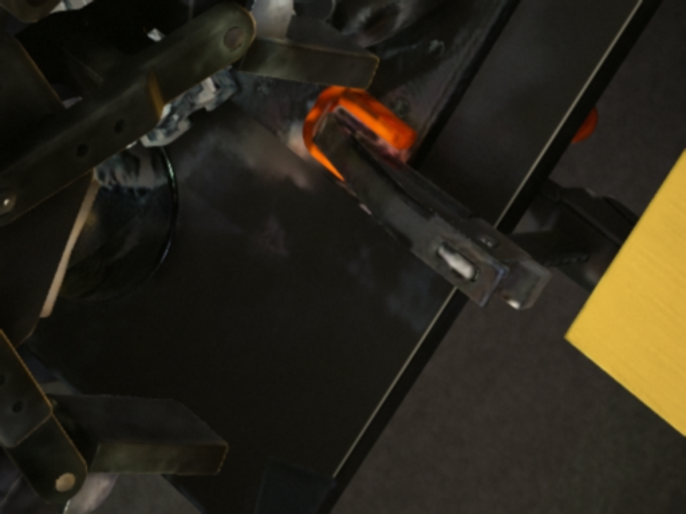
The spot at column 146, row 27 or the spot at column 591, row 198, farther from camera? The spot at column 591, row 198 is further away.
How far into the scene is the spot at column 216, row 63, counting from the camera? 0.520 meters, roughly.
Estimate the distance between the camera and the spot at column 682, row 80. Estimated at 1.691 meters.
What's the camera's distance to the spot at column 651, row 162? The depth is 1.706 meters.
The spot at column 306, row 40 or the spot at column 430, row 372, farther from camera? Farther: the spot at column 430, row 372
What is the distance between the spot at column 146, row 27 and the spot at column 216, row 63, measured point to point? ~0.023 meters
